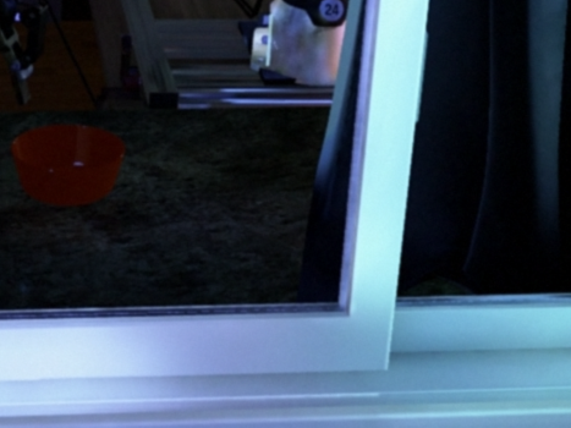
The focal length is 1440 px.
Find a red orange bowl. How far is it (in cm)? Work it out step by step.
Location: (87, 155)
Opposite edges: (15, 165), (120, 165)
Size in the image = 120 - 15 = 105 px
Actual size ≈ 10.8 cm
Distance = focal length * actual size / size in the image = 1440 * 10.8 / 105 = 148.1 cm
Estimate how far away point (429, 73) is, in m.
1.199
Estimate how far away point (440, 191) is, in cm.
128.0
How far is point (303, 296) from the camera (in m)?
1.274
